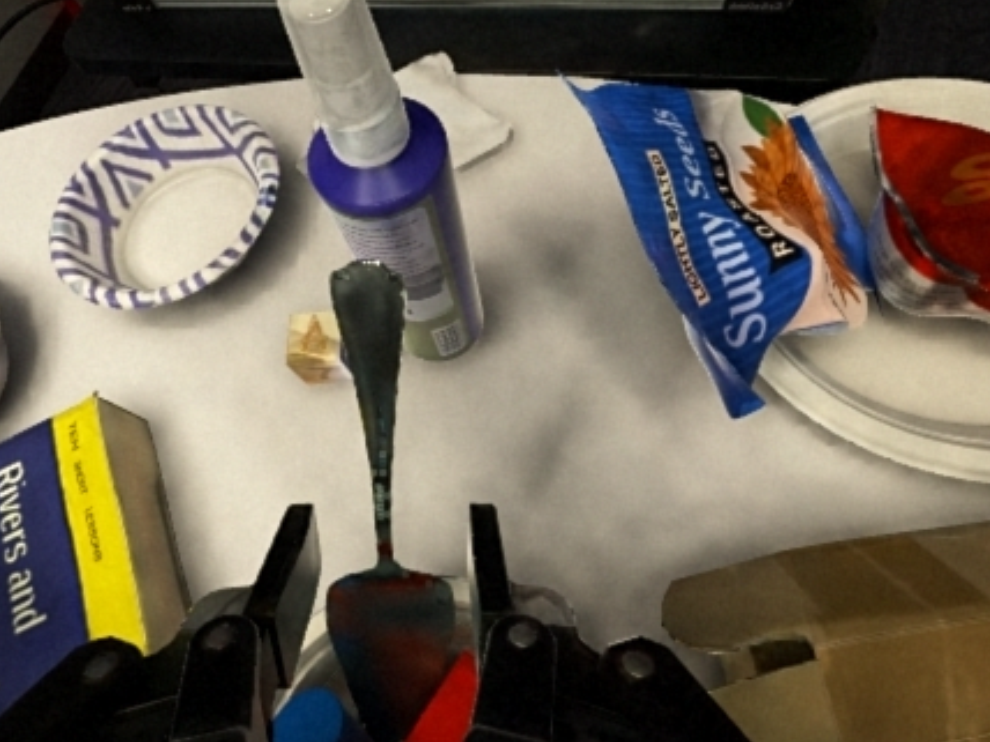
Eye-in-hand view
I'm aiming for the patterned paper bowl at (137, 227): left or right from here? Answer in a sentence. Measured against the claw, the patterned paper bowl at (137, 227) lies left.
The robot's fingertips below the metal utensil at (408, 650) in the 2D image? No.
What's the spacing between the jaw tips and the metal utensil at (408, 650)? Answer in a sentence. The distance from the fingertips to the metal utensil at (408, 650) is 9.9 centimeters.
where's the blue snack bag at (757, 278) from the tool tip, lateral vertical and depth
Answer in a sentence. The end effector reaches the blue snack bag at (757, 278) with its fingertips after moving 13.2 centimeters to the right, 4.2 centimeters up and 9.3 centimeters forward.
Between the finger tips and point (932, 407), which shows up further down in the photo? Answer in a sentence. The finger tips are further down in the photo.
